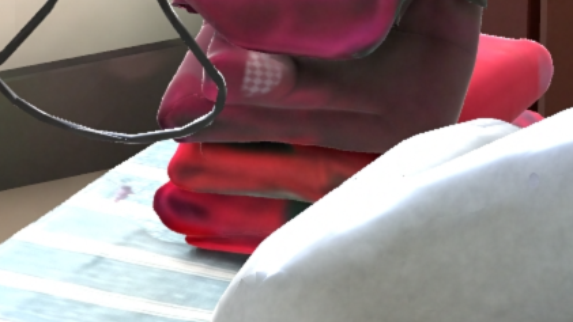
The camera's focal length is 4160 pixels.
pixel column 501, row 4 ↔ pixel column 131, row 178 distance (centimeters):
92
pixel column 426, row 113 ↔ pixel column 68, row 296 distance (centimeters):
28
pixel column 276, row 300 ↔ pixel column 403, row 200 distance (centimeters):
8
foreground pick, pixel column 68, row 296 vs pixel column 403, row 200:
pixel column 403, row 200
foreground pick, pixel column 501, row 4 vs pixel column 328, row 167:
pixel column 328, row 167
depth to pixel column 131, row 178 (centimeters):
311
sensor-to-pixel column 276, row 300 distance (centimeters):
186
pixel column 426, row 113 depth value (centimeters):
286
